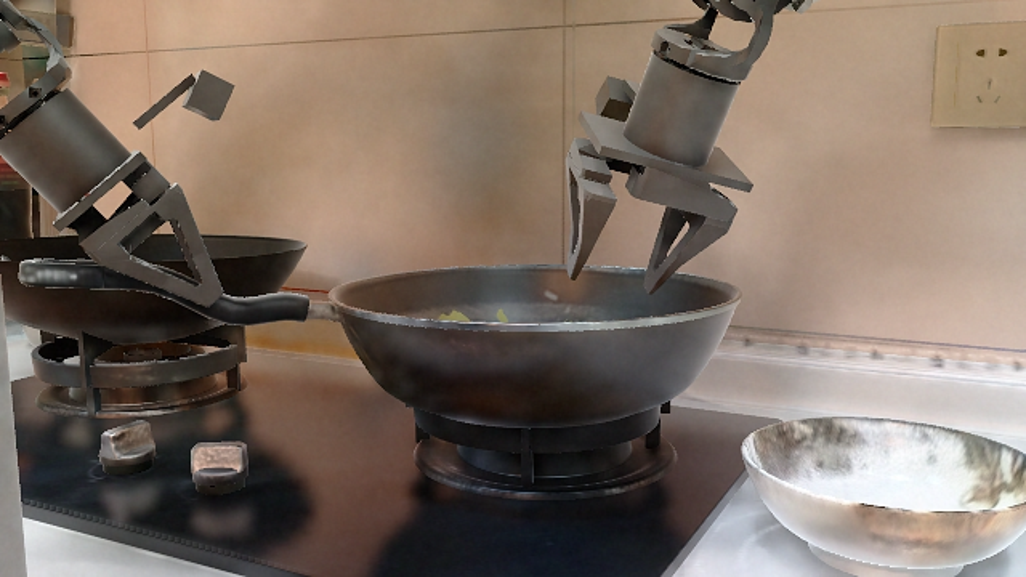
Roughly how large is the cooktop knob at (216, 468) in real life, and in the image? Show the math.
True size: about 4.0 cm
Endpoints: (191, 468), (248, 468)
Apparent size = 248 - 191 = 57 px
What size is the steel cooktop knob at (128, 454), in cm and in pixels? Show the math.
True size: about 3.7 cm
Endpoints: (119, 426), (134, 472)
Apparent size = sqrt((134 - 119)^2 + (472 - 426)^2) = 48 px
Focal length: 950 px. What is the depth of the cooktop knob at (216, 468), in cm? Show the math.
Distance = focal length * true size / apparent size = 950 * 4.0 / 57 = 66.7 cm
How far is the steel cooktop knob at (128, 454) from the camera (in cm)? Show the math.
Distance = focal length * true size / apparent size = 950 * 3.7 / 48 = 73.2 cm
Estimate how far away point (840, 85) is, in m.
0.878
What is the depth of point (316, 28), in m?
1.131
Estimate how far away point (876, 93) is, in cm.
86.5
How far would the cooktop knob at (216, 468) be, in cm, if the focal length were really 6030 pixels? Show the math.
Distance = focal length * true size / apparent size = 6030 * 4.0 / 57 = 423.2 cm
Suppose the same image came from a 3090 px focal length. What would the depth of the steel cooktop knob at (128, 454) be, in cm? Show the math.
Distance = focal length * true size / apparent size = 3090 * 3.7 / 48 = 238.2 cm
